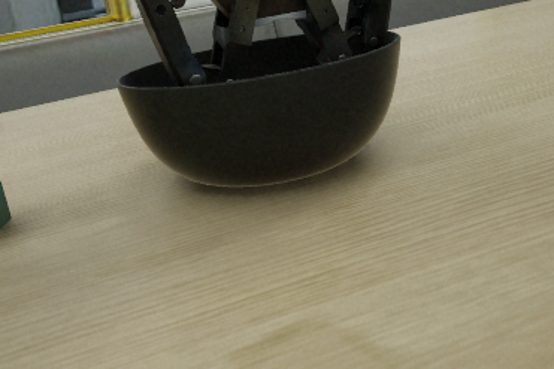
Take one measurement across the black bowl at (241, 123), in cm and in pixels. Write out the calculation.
Physical size ≈ 14.1 cm
Edge pixels: (141, 137), (395, 86)
Apparent size = √((395 - 141)² + (137 - 86)²) = 259 px
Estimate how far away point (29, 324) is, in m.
0.237
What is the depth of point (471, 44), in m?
0.700
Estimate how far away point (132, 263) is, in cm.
27.6
